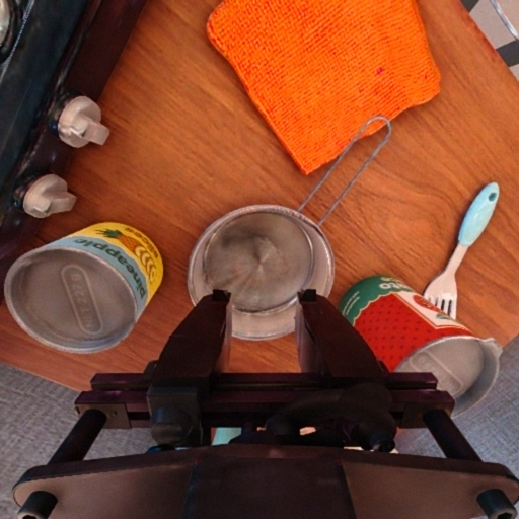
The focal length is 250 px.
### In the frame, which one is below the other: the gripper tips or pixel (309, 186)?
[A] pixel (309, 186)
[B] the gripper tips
[B]

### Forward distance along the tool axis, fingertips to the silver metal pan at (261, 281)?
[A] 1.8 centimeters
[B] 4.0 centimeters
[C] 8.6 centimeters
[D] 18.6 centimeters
[C]

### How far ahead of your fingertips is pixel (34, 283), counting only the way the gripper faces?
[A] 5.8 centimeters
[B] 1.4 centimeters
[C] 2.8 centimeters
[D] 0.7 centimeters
[C]

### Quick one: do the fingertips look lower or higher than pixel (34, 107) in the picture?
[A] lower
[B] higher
[A]

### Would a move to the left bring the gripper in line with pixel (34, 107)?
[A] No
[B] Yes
[B]

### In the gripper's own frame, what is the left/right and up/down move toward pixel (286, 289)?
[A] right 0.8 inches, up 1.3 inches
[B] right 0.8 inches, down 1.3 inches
[B]

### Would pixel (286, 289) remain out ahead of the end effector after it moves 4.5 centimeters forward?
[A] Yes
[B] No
[A]

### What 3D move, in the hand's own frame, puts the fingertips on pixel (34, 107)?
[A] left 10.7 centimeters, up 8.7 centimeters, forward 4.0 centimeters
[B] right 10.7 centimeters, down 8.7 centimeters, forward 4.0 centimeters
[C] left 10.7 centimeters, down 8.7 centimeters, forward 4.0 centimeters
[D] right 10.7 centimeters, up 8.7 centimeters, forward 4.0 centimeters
[A]

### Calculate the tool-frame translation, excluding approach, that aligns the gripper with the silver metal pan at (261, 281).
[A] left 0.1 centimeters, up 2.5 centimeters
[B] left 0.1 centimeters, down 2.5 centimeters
[B]

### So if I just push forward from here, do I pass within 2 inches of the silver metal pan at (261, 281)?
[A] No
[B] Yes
[B]

